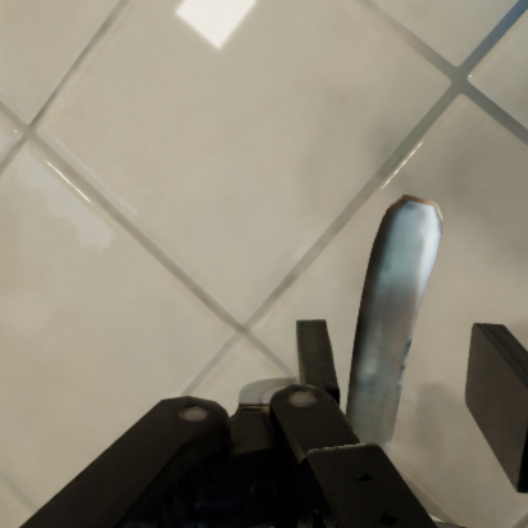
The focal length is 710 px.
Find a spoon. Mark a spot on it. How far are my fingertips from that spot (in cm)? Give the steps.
Where the fingertips would meet: at (395, 359), depth ≈ 17.0 cm
Spoon: at (415, 256), depth ≈ 14.7 cm
Forward = object depth − fingertip depth = 14.7 − 17.0 = -2.3 cm
Right of the fingertips ≈ 0.0 cm
Down from the fingertips ≈ -2.5 cm
Total distance = √(forward² + right² + down²) = √((-2.3)² + 0.0² + (-2.5)²) = 3.4 cm
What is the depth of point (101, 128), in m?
0.26
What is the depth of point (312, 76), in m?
0.24
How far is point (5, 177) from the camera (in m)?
0.27
